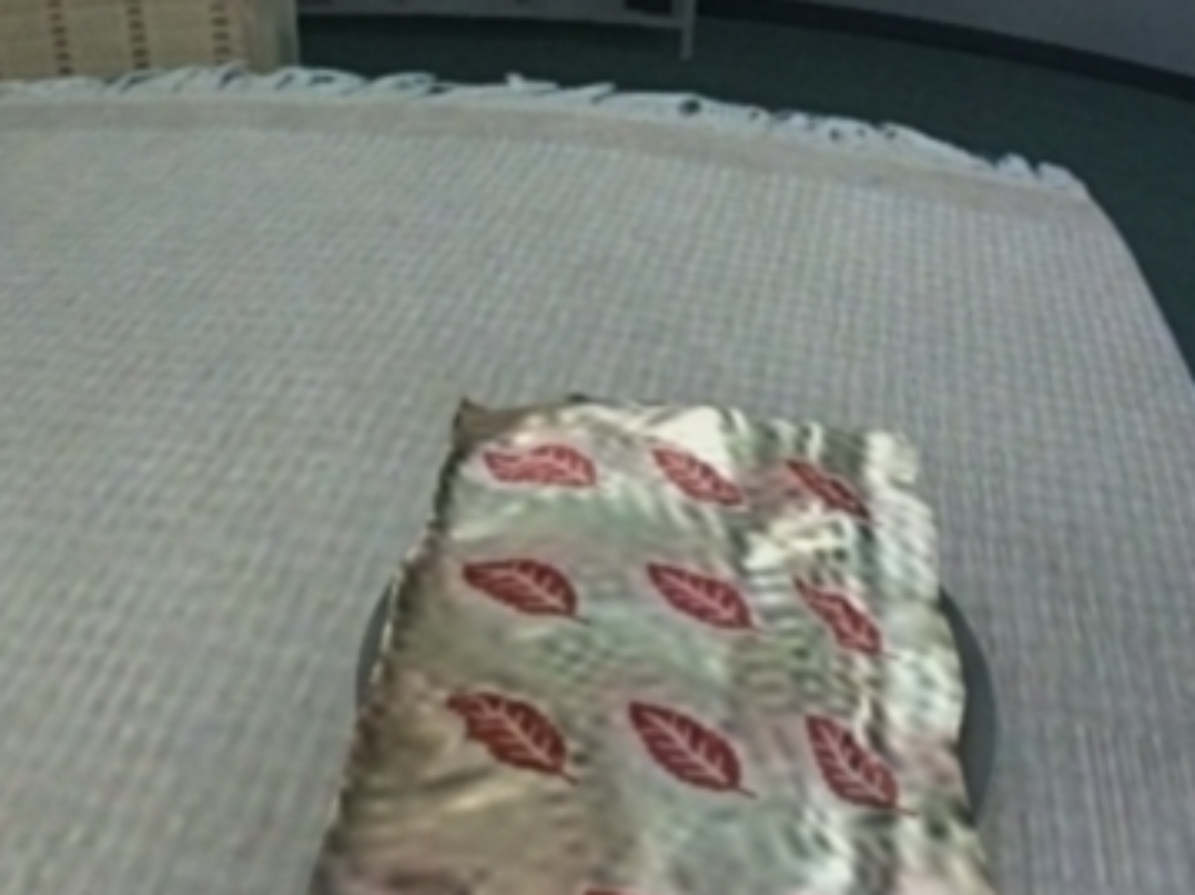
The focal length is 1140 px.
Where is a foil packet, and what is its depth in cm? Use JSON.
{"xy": [710, 793], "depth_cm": 19.3}
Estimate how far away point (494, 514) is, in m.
0.25
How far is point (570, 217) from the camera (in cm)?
48.1
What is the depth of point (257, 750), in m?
0.28
